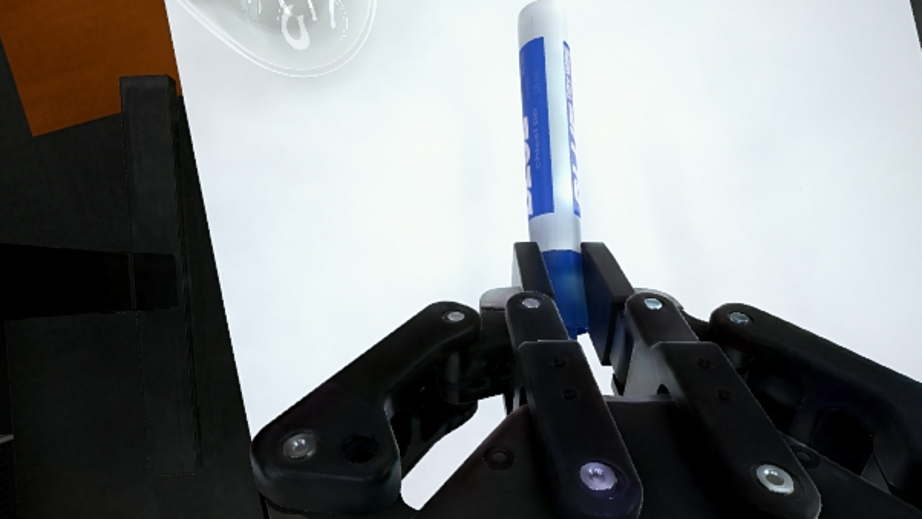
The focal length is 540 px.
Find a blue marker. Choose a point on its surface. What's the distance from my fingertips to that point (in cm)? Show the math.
Where the fingertips would meet: pixel (556, 270), depth ≈ 17.4 cm
Blue marker: pixel (541, 37), depth ≈ 18.3 cm
Forward = object depth − fingertip depth = 18.3 − 17.4 = 0.9 cm
Right of the fingertips ≈ -0.3 cm
Down from the fingertips ≈ -7.9 cm
Straight-line distance = √(forward² + right² + down²) = √(0.9² + (-0.3)² + (-7.9)²) = 8.0 cm
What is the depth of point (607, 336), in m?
0.143
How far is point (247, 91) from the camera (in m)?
0.295
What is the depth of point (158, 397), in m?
0.826
